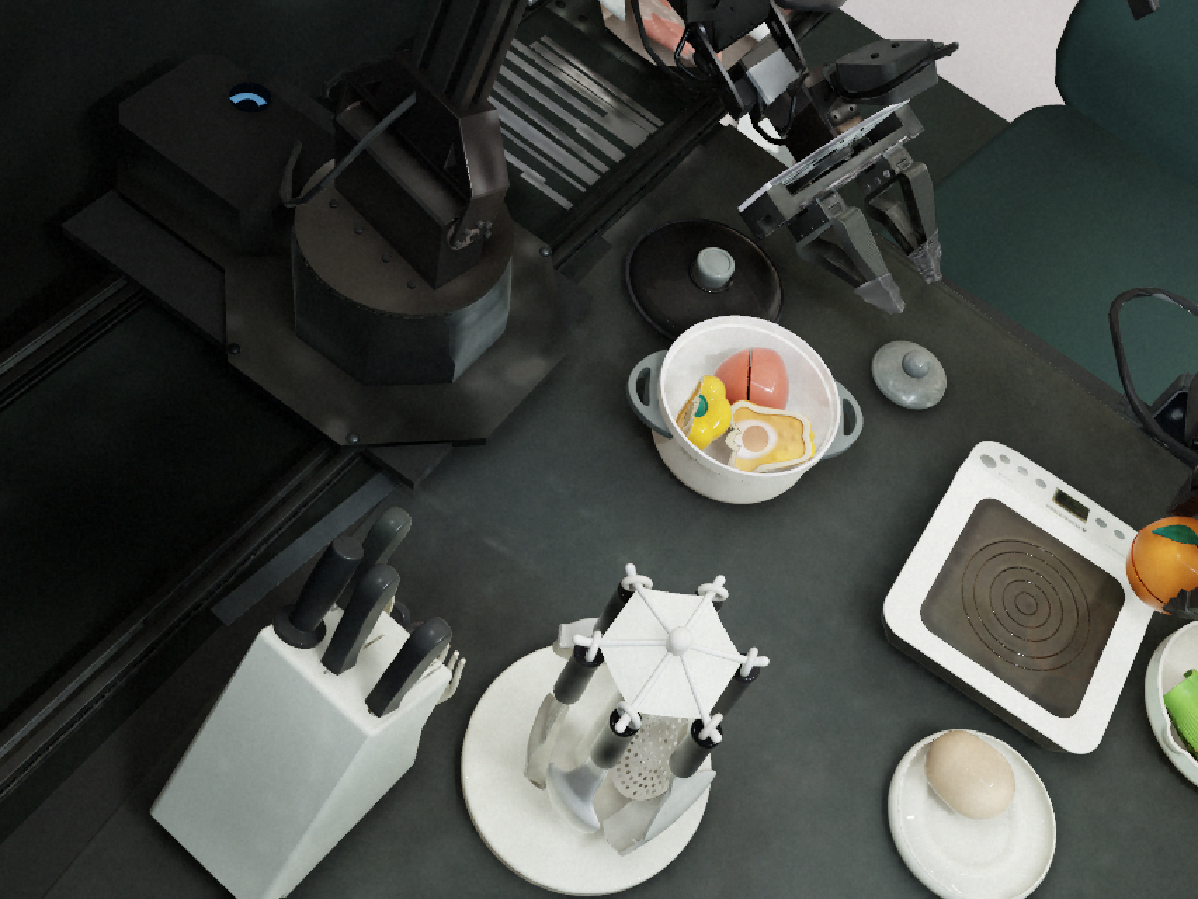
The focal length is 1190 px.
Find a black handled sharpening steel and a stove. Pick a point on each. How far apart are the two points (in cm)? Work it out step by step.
Black handled sharpening steel: pixel (313, 604), depth: about 51.8 cm
Stove: pixel (972, 611), depth: about 74.0 cm
Difference in the image plane: about 33.9 cm
Depth difference = 74.0 - 51.8 = 22.2 cm
Total distance = sqrt(difference in the image plane^2 + depth difference^2) = sqrt(33.9^2 + 22.2^2) = 40.5 cm
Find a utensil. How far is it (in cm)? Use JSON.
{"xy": [580, 788], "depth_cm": 58.0}
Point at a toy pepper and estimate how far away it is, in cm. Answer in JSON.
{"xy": [707, 408], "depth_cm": 73.7}
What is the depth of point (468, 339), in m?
0.703
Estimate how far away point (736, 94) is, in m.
0.788
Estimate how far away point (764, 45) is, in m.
0.782
